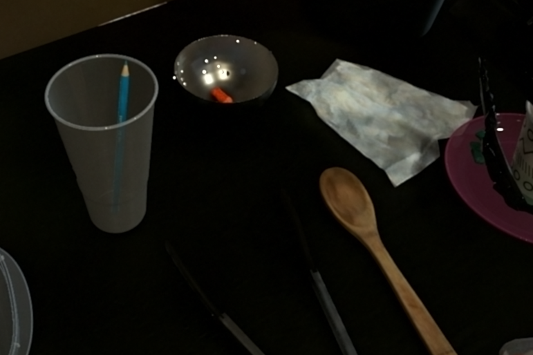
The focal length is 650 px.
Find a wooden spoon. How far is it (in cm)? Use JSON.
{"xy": [333, 192], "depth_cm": 68.8}
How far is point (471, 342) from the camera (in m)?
0.57
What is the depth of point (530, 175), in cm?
64.5
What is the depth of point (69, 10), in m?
0.90
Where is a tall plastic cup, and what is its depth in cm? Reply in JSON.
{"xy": [115, 155], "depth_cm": 56.5}
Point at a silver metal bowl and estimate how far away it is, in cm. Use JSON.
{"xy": [209, 70], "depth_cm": 82.0}
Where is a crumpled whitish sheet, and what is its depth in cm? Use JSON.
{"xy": [376, 111], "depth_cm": 78.2}
